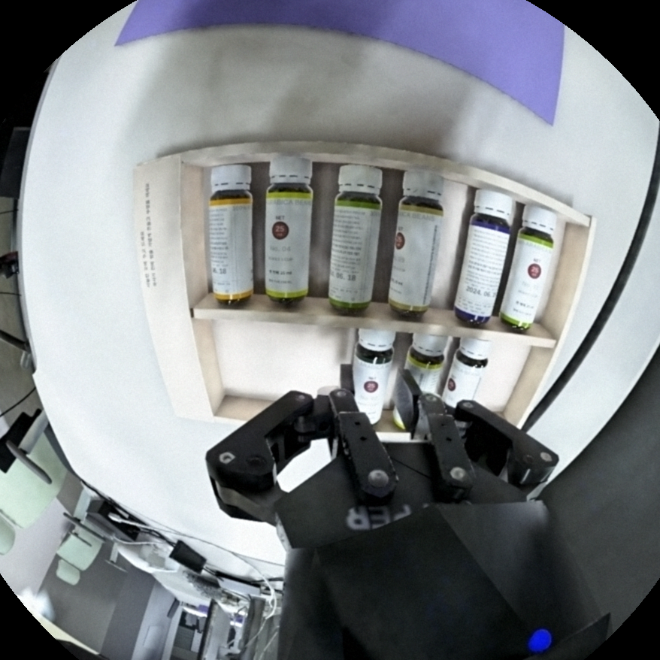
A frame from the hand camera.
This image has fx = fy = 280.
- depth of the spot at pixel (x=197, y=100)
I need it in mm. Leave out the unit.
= 118
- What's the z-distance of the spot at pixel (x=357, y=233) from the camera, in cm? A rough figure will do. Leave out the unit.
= 13
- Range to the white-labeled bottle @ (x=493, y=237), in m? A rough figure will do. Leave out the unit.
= 0.12
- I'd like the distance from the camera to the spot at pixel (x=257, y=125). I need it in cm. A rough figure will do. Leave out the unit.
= 13
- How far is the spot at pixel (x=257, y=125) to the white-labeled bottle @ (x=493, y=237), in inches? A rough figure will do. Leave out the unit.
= 6
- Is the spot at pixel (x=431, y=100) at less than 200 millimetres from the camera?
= yes
